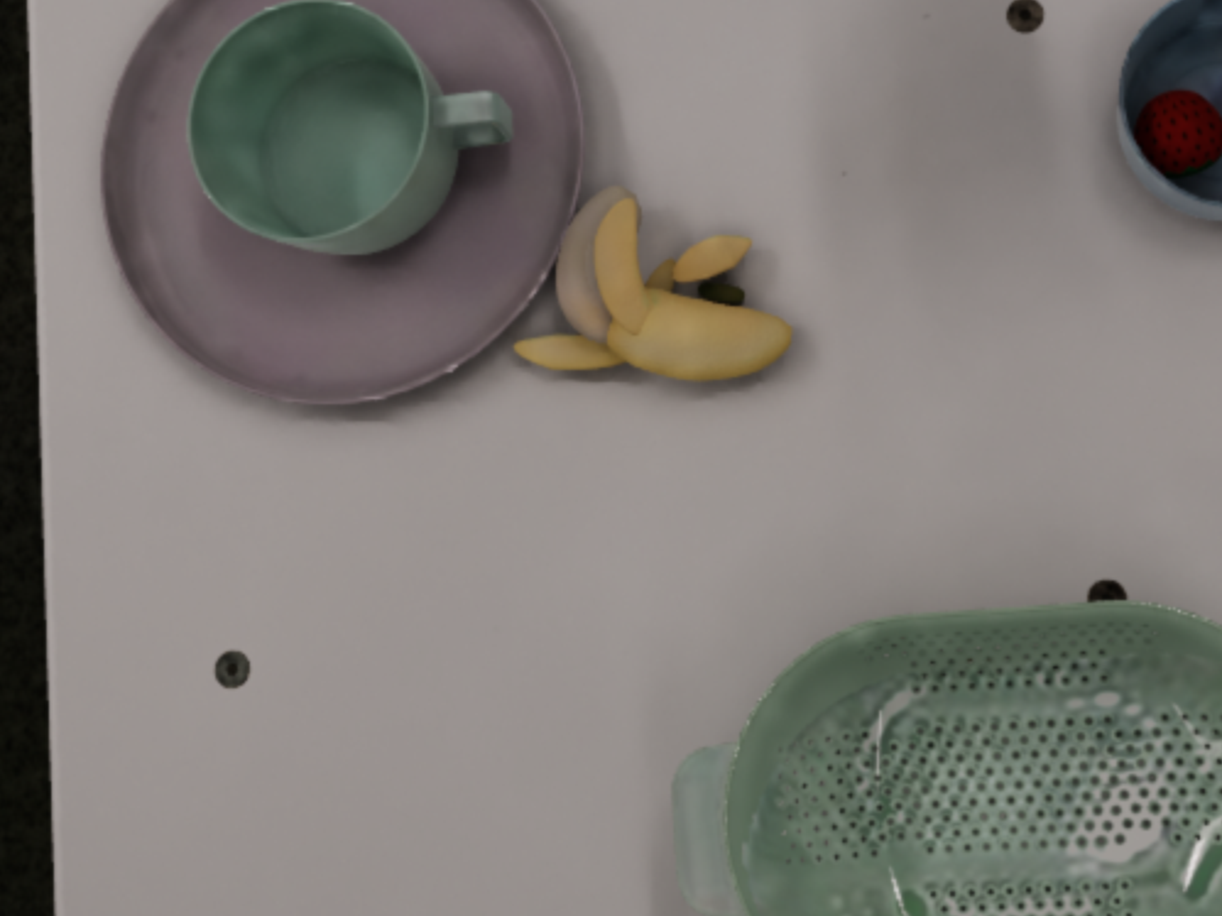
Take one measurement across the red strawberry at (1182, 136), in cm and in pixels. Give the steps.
True span ≈ 4.4 cm
Opposite edges: (1148, 101), (1211, 165)
Span in pixels = √((1211 − 1148)² + (165 − 101)²) = 90 px
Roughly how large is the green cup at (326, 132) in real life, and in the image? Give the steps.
True span ≈ 13.6 cm
Opposite edges: (210, 56), (440, 206)
Span in pixels = √((440 − 210)² + (206 − 56)²) = 275 px
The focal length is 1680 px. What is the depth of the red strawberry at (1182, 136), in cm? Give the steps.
Distance from the camera = focal length × true span / span in pixels = 1680 × 4.4 / 90 = 82.1 cm
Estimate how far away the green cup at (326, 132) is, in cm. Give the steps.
Distance from the camera = focal length × true span / span in pixels = 1680 × 13.6 / 275 = 83.1 cm
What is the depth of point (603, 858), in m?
0.844
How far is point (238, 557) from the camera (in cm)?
89.2
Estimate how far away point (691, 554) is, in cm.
86.2
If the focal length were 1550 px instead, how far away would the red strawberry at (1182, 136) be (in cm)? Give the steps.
Distance from the camera = focal length × true span / span in pixels = 1550 × 4.4 / 90 = 75.8 cm
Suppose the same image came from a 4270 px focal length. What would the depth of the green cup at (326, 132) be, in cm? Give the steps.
Distance from the camera = focal length × true span / span in pixels = 4270 × 13.6 / 275 = 211.2 cm
